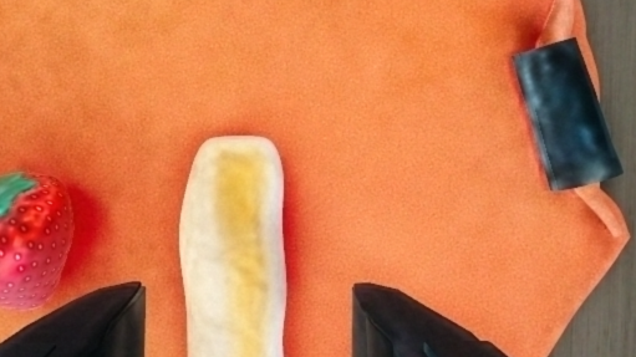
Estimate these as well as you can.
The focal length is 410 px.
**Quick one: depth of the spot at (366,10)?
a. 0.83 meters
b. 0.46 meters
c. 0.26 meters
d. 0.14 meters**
d. 0.14 meters

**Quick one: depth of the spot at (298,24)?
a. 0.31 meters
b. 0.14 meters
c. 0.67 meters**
b. 0.14 meters

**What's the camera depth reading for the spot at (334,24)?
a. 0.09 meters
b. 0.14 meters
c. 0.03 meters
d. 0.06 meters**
b. 0.14 meters

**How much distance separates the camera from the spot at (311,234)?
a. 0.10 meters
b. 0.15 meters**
b. 0.15 meters

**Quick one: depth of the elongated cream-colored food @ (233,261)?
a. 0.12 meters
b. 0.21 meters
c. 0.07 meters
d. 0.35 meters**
a. 0.12 meters

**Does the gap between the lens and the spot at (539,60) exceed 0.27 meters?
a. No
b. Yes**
a. No

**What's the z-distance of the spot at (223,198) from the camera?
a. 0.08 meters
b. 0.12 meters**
b. 0.12 meters

